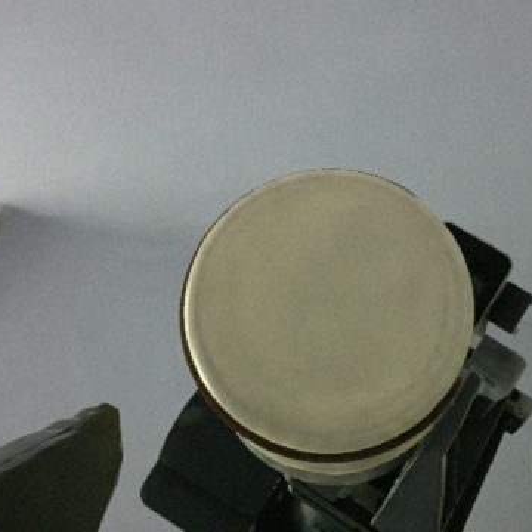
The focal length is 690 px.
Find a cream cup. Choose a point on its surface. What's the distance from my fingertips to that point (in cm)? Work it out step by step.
Where the fingertips would meet: pixel (324, 411), depth ≈ 13.5 cm
Cream cup: pixel (321, 393), depth ≈ 14.5 cm
Forward = object depth - fingertip depth = 14.5 - 13.5 = 1.0 cm
Right of the fingertips ≈ -0.1 cm
Down from the fingertips ≈ -0.2 cm
Total distance = √(forward² + right² + down²) = √(1.0² + (-0.1)² + (-0.2)²) = 1.0 cm
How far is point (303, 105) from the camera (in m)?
0.728
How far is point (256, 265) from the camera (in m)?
0.153
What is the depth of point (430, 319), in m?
0.150
